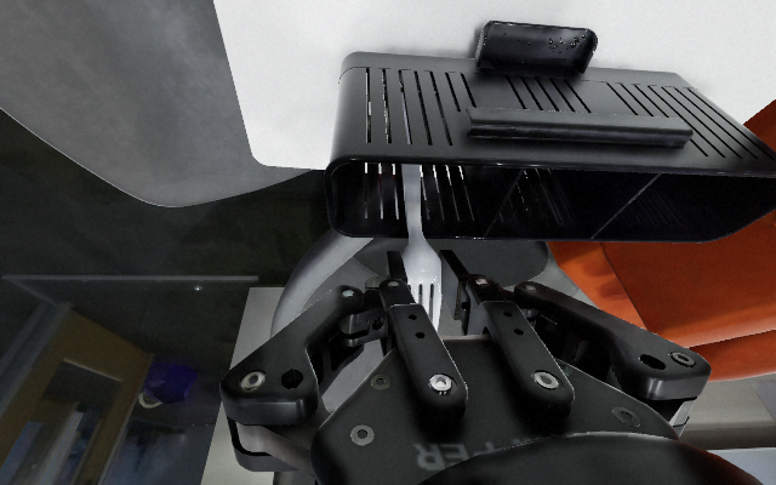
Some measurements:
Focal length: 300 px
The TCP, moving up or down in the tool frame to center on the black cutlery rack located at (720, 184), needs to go 0.04 metres up.
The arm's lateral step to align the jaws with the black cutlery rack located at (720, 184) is 0.21 metres to the right.
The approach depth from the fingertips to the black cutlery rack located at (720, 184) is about 0.03 metres.
